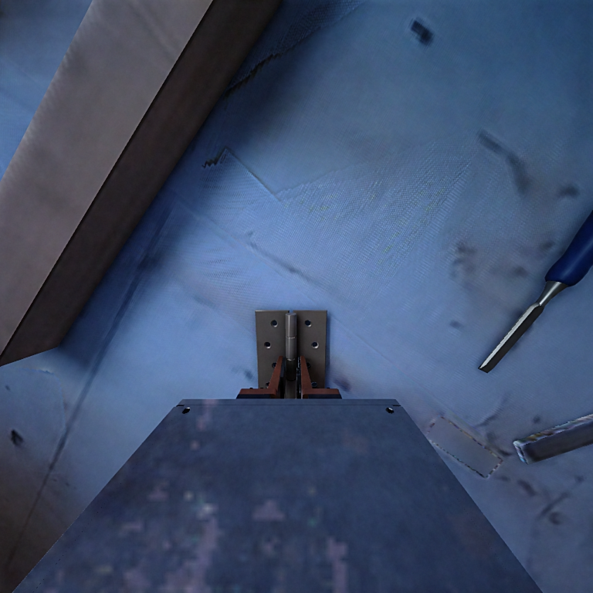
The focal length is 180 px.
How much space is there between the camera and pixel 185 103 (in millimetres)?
146

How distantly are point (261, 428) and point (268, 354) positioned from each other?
104 mm

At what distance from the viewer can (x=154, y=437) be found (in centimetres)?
9.4

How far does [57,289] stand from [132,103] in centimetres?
16.6

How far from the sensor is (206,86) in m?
0.15

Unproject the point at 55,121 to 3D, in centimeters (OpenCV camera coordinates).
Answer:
(-17.3, -12.5, 13.1)

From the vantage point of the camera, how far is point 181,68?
0.13 metres

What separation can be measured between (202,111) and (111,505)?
25.9cm

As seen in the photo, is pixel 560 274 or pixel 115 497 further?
pixel 560 274

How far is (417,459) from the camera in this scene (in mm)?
83

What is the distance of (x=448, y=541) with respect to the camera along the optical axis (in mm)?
58

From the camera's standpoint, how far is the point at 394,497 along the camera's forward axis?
0.07 metres

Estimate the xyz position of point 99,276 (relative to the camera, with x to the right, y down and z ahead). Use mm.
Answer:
(-204, -21, 190)

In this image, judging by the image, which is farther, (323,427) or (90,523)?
(323,427)

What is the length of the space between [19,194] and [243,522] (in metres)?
0.26

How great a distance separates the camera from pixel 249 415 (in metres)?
0.11

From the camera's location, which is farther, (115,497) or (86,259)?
(86,259)

